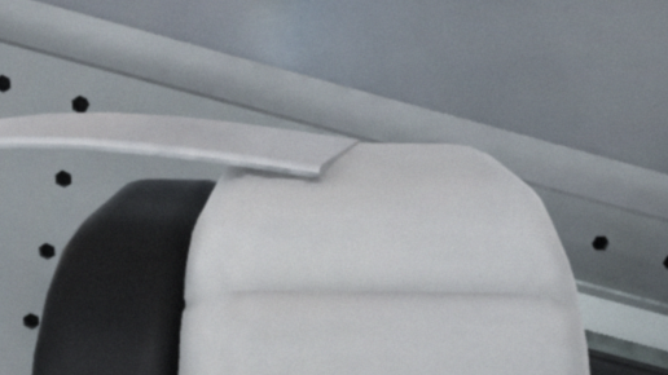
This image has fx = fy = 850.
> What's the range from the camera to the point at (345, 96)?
Approximately 28.7 cm.
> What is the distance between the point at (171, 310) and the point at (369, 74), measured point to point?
Approximately 18.5 cm.
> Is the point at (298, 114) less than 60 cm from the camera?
Yes.
